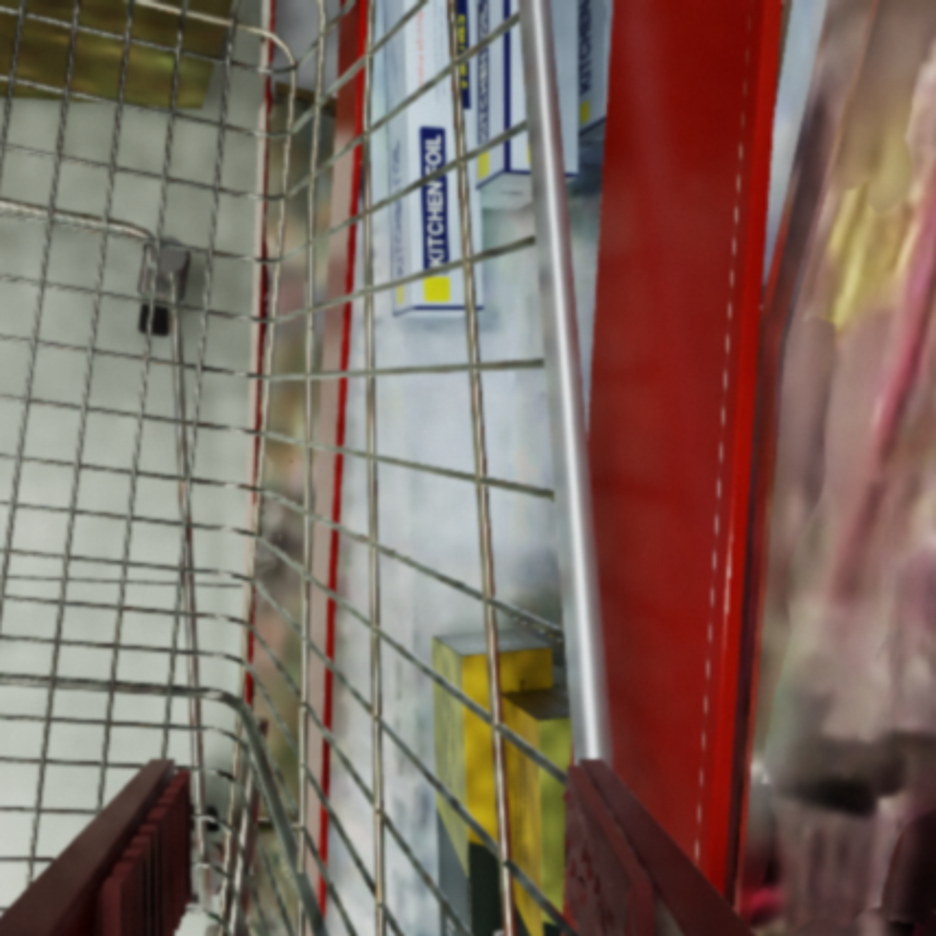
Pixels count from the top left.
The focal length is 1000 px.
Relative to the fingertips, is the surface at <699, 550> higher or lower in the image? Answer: The surface at <699, 550> is higher in the image.
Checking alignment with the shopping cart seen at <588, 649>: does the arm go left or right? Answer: Right, that's it.
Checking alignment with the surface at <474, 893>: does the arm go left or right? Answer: Right, that's it.
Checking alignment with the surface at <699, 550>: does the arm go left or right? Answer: Right, that's it.
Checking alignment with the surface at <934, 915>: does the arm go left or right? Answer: Right, that's it.
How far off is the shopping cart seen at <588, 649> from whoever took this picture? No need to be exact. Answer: Around 8 in.
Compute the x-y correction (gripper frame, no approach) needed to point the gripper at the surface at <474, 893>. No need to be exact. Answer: Move the gripper 2 in right and 7 in down.
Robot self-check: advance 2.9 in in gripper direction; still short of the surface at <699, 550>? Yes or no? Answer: No
